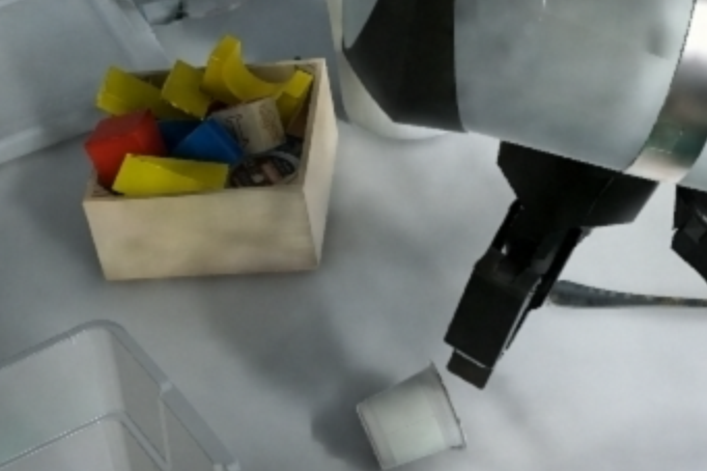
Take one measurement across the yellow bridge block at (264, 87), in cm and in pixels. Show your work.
Real size ≈ 6.4 cm
Opposite edges: (207, 60), (302, 105)
Size in pixels = √((302 − 207)² + (105 − 60)²) = 105 px
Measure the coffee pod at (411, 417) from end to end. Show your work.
Real size ≈ 4.6 cm
Opposite edges: (368, 437), (451, 401)
Size in pixels = √((451 − 368)² + (437 − 401)²) = 90 px
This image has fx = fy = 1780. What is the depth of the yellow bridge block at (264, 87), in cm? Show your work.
Distance = focal length × real size / size in pixels = 1780 × 6.4 / 105 = 108.5 cm
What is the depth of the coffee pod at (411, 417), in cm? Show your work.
Distance = focal length × real size / size in pixels = 1780 × 4.6 / 90 = 91.0 cm
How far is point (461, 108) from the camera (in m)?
0.620
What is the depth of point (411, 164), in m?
1.118
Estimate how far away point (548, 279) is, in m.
0.827
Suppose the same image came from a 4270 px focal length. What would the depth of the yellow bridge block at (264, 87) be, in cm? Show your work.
Distance = focal length × real size / size in pixels = 4270 × 6.4 / 105 = 260.3 cm
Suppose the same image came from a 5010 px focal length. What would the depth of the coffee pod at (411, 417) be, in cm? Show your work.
Distance = focal length × real size / size in pixels = 5010 × 4.6 / 90 = 256.1 cm
